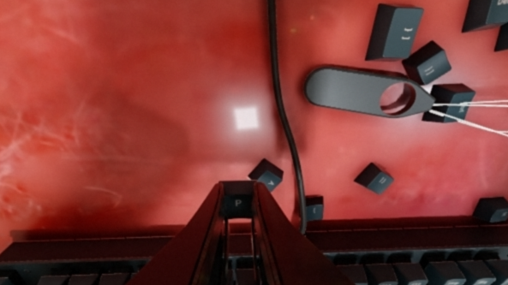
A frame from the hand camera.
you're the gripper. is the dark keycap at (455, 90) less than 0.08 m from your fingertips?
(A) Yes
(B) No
B
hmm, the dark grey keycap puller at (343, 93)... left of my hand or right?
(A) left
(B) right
B
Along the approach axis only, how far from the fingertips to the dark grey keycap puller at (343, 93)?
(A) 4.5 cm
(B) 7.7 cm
A
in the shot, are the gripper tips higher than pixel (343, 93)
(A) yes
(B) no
B
